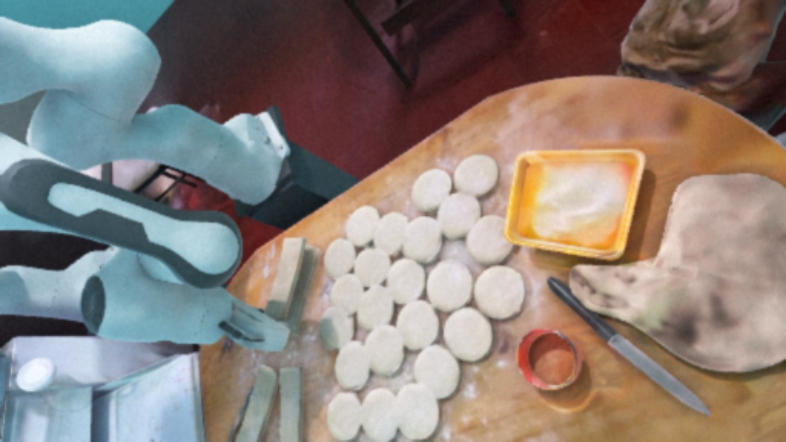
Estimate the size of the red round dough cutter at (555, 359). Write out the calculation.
Physical size ≈ 7.4 cm
Edge pixels: (515, 359), (581, 359)
Size in pixels = 581 - 515 = 66 px
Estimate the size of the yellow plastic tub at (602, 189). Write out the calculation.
Physical size ≈ 15.1 cm
Edge pixels: (511, 186), (634, 206)
Size in pixels = √((634 - 511)² + (206 - 186)²) = 125 px
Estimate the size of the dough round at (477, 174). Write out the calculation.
Physical size ≈ 6.5 cm
Edge pixels: (469, 194), (485, 155)
Size in pixels = √((485 - 469)² + (194 - 155)²) = 42 px
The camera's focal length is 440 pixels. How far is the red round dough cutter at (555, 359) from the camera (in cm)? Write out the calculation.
Depth = focal length · physical size / size in pixels = 440 · 7.4 / 66 = 49.3 cm
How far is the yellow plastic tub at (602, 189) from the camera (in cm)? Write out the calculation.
Depth = focal length · physical size / size in pixels = 440 · 15.1 / 125 = 53.2 cm
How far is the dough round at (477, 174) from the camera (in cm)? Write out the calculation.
Depth = focal length · physical size / size in pixels = 440 · 6.5 / 42 = 68.1 cm
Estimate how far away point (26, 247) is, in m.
1.565
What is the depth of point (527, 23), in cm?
152.5
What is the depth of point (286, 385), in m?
0.753
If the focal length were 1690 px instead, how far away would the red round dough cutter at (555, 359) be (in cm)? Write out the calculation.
Depth = focal length · physical size / size in pixels = 1690 · 7.4 / 66 = 189.5 cm
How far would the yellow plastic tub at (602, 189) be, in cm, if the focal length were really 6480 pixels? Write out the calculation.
Depth = focal length · physical size / size in pixels = 6480 · 15.1 / 125 = 782.8 cm
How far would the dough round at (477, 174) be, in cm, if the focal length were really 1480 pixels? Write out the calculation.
Depth = focal length · physical size / size in pixels = 1480 · 6.5 / 42 = 229.0 cm
